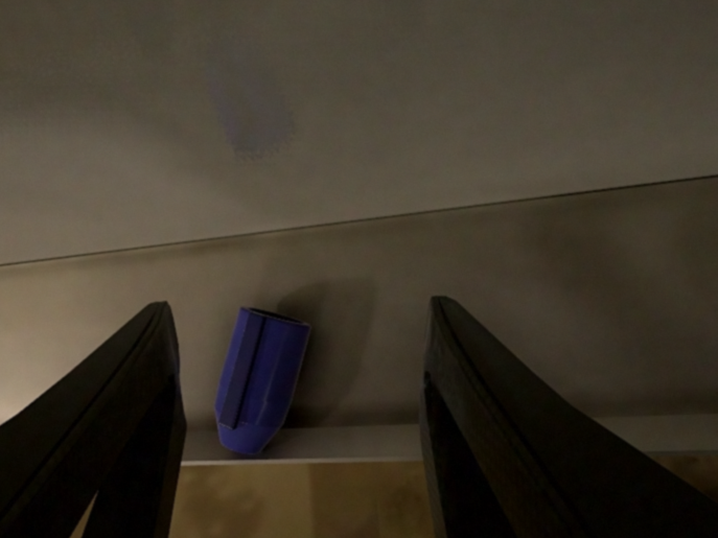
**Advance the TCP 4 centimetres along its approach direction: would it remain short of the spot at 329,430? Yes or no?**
No.

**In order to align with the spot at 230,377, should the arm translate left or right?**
Left for the spot at 230,377.

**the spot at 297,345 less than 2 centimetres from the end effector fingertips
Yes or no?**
No.

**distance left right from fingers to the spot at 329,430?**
Roughly 0.7 centimetres right for the spot at 329,430.

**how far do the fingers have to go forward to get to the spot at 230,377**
2.4 centimetres in the pointing direction.

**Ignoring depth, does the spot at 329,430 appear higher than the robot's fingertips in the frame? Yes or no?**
No.

